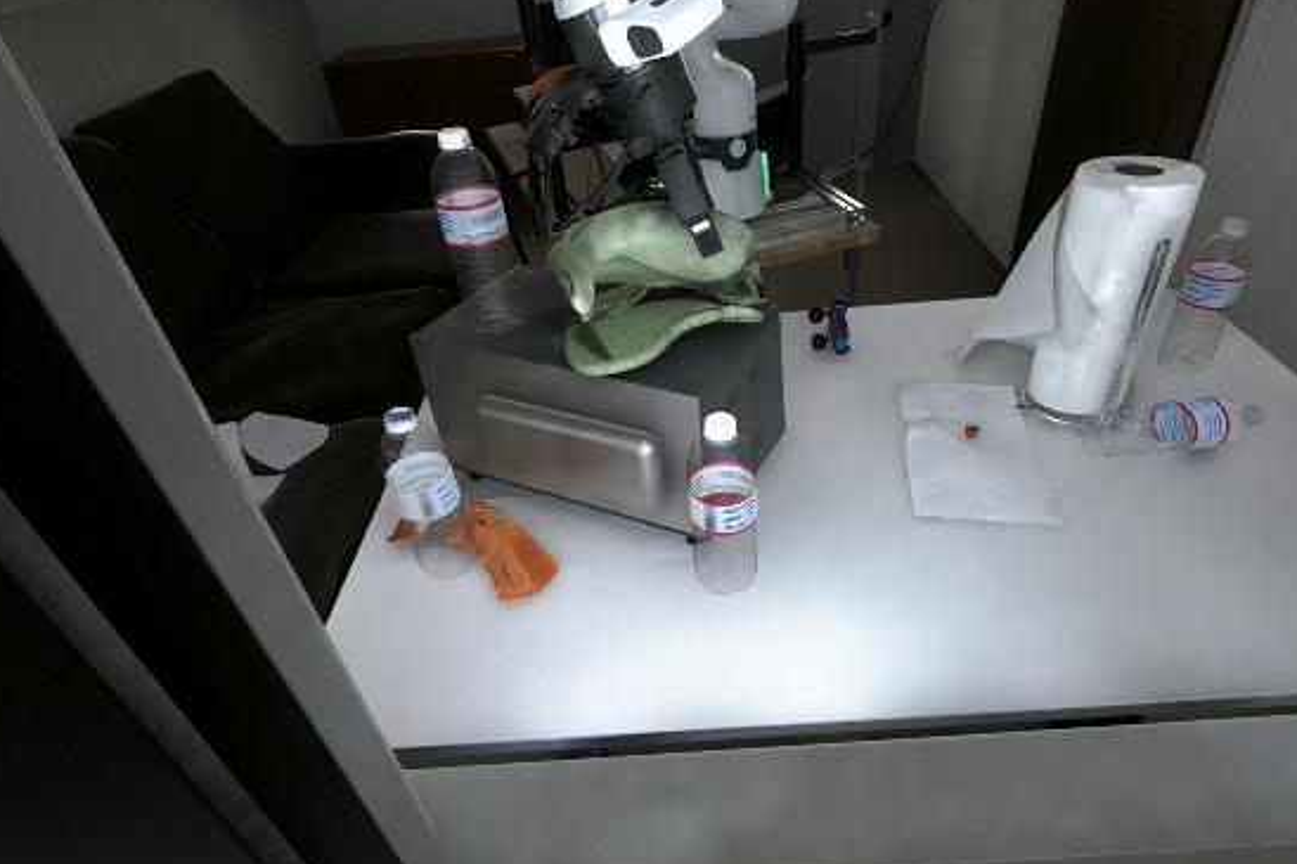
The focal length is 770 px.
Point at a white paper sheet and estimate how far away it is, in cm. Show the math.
Position in the image: (1009, 476)
Opposite edges: (906, 454), (1036, 454)
Span in the image = 1036 − 906 = 130 px
Actual span ≈ 15.5 cm
Distance = focal length × actual span / span in the image = 770 × 15.5 / 130 = 91.8 cm
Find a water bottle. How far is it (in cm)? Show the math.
Position in the image: (486, 228)
Opposite edges: (454, 149), (503, 330)
Span in the image = √((503 − 454)² + (330 − 149)²) = 188 px
Actual span ≈ 17.7 cm
Distance = focal length × actual span / span in the image = 770 × 17.7 / 188 = 72.5 cm
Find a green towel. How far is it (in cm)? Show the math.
Position in the image: (623, 344)
Opposite edges: (637, 203), (672, 342)
Span in the image = √((672 − 637)² + (342 − 203)²) = 143 px
Actual span ≈ 13.0 cm
Distance = focal length × actual span / span in the image = 770 × 13.0 / 143 = 70.0 cm
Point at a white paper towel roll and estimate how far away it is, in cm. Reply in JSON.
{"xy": [1080, 334], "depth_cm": 90.6}
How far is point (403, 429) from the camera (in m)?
0.724
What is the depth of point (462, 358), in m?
0.827
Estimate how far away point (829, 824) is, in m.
0.565
